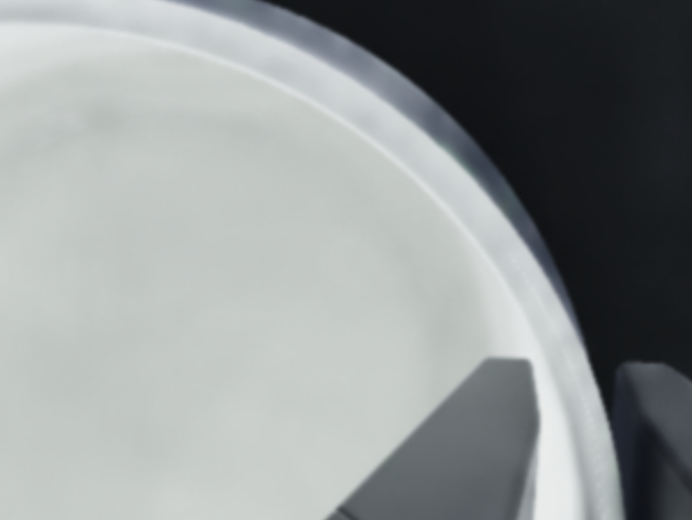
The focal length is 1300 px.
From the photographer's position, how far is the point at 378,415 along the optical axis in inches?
6.73

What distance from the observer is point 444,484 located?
0.263 feet

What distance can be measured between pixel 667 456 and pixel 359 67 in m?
0.04

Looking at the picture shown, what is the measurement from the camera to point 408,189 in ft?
0.54

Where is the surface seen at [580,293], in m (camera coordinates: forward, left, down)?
(0.196, -0.036, 0.005)

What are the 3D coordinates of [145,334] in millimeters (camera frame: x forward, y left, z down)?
(169, 25, 9)

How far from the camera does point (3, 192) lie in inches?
6.58

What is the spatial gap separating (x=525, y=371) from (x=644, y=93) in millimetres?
103

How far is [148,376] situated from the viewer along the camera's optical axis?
17.0cm

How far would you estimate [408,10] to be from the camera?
0.20m

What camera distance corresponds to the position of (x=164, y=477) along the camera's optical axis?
17.1 centimetres

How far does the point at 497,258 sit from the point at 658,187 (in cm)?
11.4

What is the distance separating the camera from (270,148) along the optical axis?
16.7cm

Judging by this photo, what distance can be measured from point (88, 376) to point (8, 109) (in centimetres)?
3.5

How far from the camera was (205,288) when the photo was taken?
0.554 feet

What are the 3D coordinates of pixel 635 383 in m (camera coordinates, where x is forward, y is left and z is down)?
(0.100, -0.023, 0.010)
